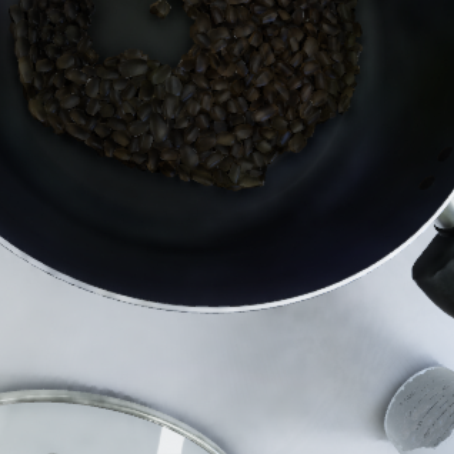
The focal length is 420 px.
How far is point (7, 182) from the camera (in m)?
0.17
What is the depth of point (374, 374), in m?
0.24
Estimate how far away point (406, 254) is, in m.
0.24
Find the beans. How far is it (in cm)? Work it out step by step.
Pixel: (162, 80)
Opposite edges: (163, 64), (163, 173)
Size in the image = 173 - 64 = 109 px
Actual size ≈ 5.7 cm
Distance from the camera = focal length · actual size / size in the image = 420 · 5.7 / 109 = 22.0 cm
